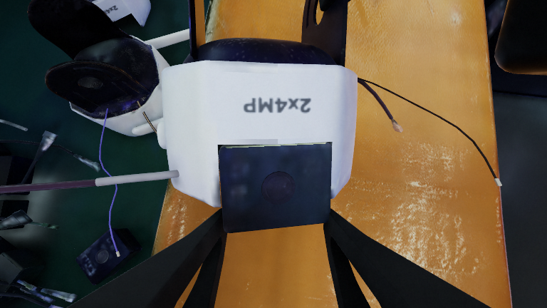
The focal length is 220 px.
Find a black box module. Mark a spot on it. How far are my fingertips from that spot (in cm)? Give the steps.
Where the fingertips would meet: at (275, 217), depth ≈ 12.1 cm
Black box module: at (301, 185), depth ≈ 10.5 cm
Ahead = object depth - fingertip depth = 10.5 - 12.1 = -1.6 cm
Right of the fingertips ≈ 1.2 cm
Down from the fingertips ≈ -2.0 cm
Distance = √(ahead² + right² + down²) = √((-1.6)² + 1.2² + (-2.0)²) = 2.8 cm
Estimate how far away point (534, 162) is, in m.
1.042
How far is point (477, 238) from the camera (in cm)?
29.1
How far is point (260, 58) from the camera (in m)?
0.099
